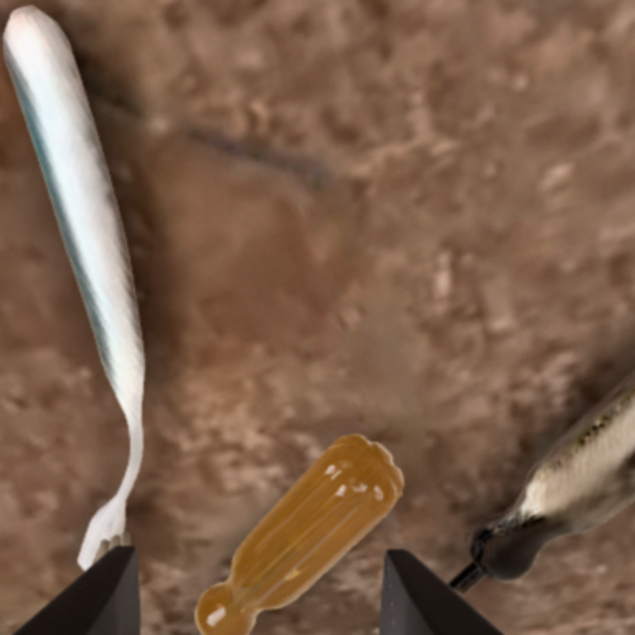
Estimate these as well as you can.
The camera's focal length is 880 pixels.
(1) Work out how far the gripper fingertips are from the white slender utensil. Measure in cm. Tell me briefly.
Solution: Around 6.9 centimetres to the white slender utensil.
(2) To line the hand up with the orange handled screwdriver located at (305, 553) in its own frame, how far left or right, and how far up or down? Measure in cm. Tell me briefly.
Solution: It's 0.9 centimetres right and 3.4 centimetres down.
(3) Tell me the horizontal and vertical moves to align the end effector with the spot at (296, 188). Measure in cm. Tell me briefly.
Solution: Go 0.6 centimetres right and 3.9 centimetres up.
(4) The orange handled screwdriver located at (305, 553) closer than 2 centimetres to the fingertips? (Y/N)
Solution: N
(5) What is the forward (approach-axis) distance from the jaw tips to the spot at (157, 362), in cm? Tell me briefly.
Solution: I'd say 6.2 centimetres.
